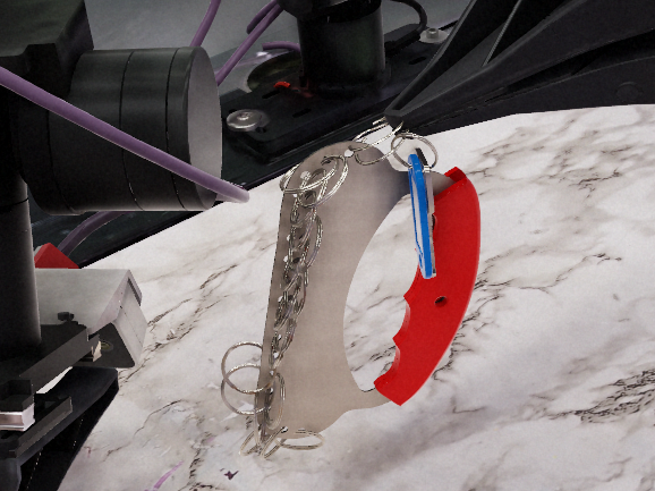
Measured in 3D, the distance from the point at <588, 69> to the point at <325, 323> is 14.6 cm.
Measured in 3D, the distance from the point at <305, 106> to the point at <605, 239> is 24.6 cm.
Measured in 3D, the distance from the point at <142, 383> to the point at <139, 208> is 22.7 cm.
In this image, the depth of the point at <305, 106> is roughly 76.5 cm.
